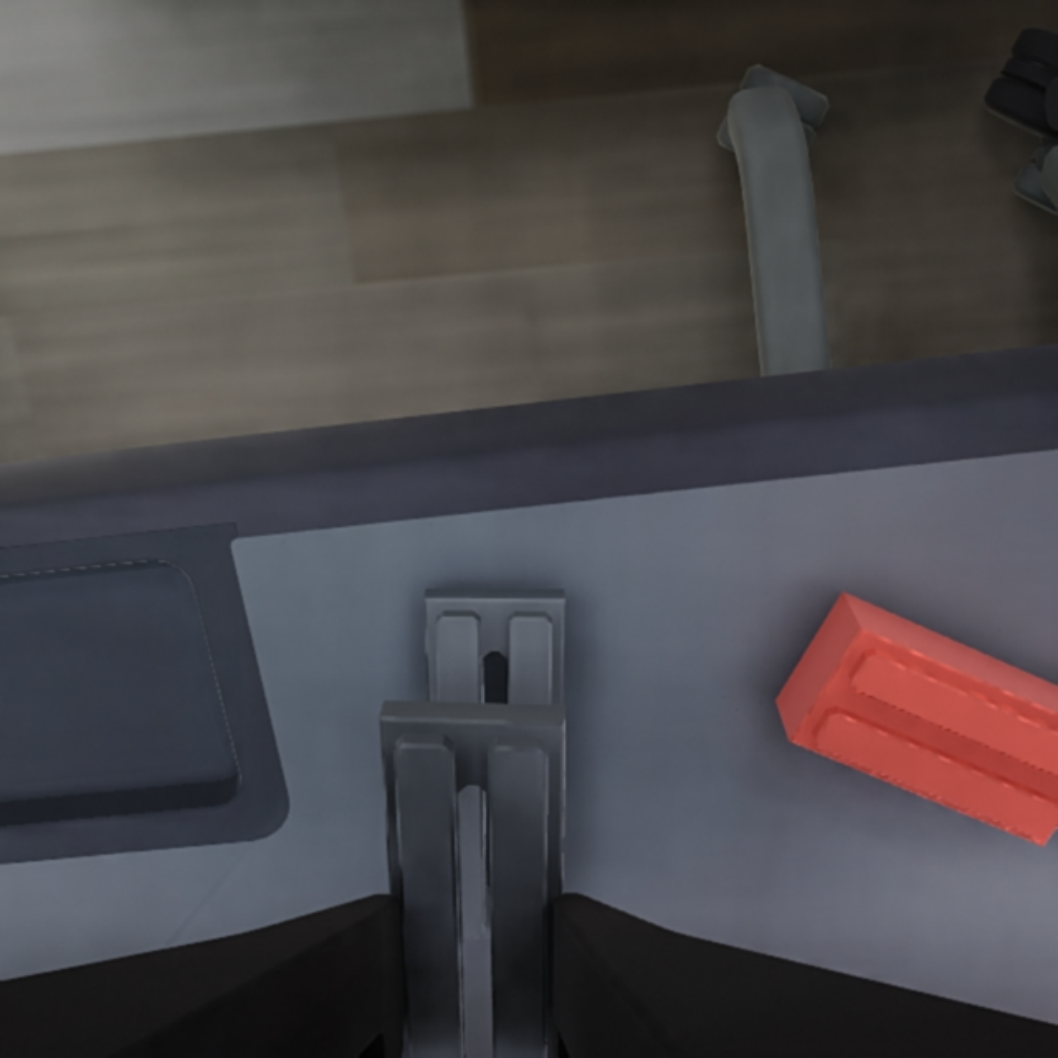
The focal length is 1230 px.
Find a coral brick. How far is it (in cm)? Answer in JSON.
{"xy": [994, 718], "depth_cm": 13.4}
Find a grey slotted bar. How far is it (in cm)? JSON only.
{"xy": [422, 782], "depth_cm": 10.5}
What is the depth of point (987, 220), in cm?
73.3
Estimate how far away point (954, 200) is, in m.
0.729
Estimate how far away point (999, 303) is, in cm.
75.2
